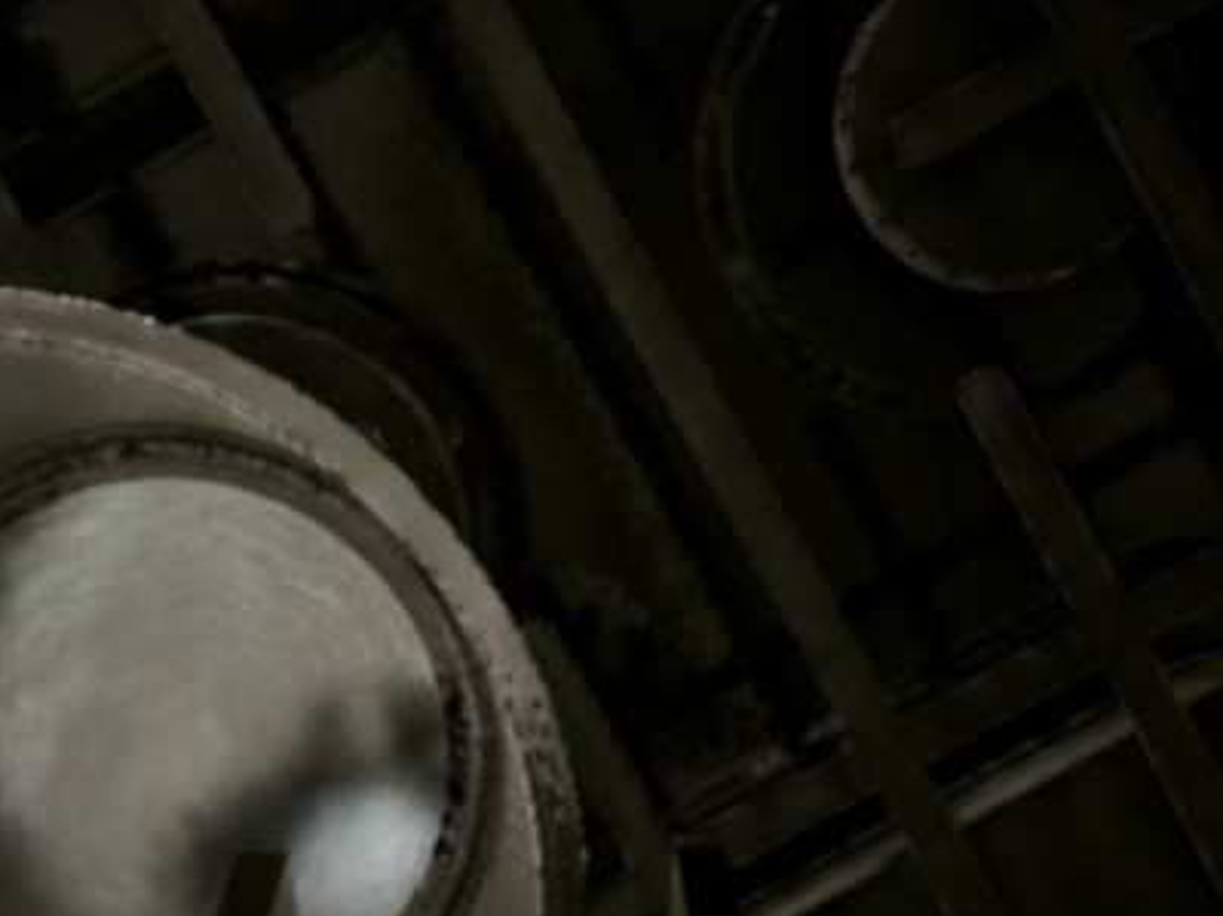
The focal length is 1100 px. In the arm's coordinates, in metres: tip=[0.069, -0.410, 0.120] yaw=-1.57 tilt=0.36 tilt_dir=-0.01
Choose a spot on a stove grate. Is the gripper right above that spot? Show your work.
Stove grate: at (1184, 215)
Spot straight below the gripper: (498, 779)
Error right in the picture ≈ 0.133 m
Error up in the picture ≈ 0.108 m
Picture right, in the arm's axes = (cos(yaw), sin(yaw)) = (cos(-1.57), sin(-1.57)) = (0.001, -1.000)
Picture up, in the arm's axes = (-sin(yaw), cos(yaw)) = (1.000, 0.001)
Move = error right × picture right + error up × picture up = 0.133 × (0.001, -1.000) + 0.108 × (1.000, 0.001) = (0.108, -0.133) m
Goal = tip + move = (0.069, -0.410) + (0.108, -0.133) = (0.177, -0.543) m
Distance to move = √(0.108² + (-0.133)²) = 0.171 m
Lined up (within 0.02 m)? 0.171 ≥ 0.02, so no
